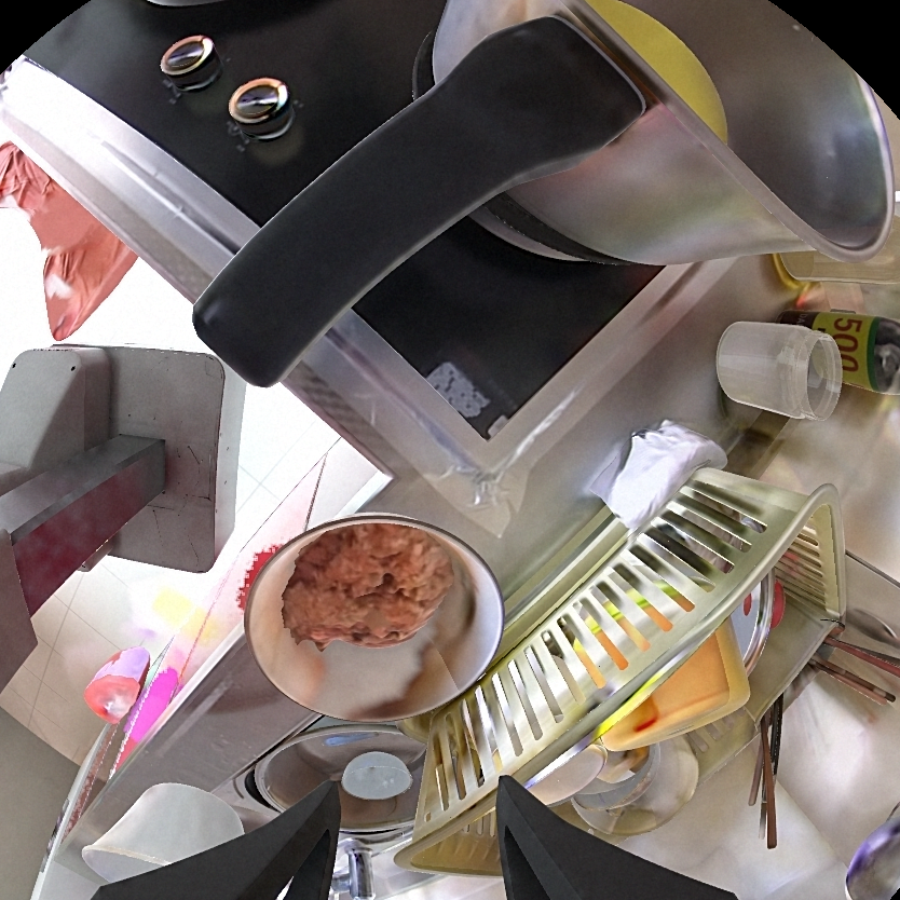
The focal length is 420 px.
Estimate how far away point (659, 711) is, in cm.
23.3
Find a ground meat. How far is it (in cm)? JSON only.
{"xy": [338, 578], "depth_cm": 31.4}
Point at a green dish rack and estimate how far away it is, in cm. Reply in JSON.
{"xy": [672, 649], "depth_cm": 21.0}
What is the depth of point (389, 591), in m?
0.322
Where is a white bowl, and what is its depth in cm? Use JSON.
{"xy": [333, 671], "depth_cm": 35.1}
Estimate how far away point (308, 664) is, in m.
0.339
